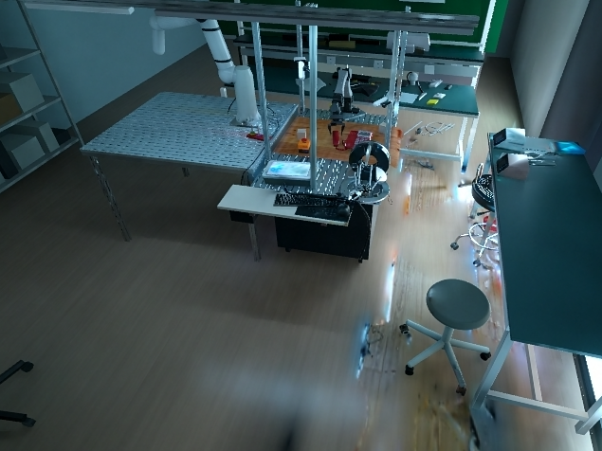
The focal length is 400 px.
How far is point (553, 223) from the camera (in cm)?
216.5
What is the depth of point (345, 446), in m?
1.977
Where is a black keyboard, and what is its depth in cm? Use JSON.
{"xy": [316, 202], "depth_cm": 226.0}
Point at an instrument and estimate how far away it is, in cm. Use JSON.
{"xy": [508, 165], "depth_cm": 248.1}
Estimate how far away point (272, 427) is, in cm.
204.5
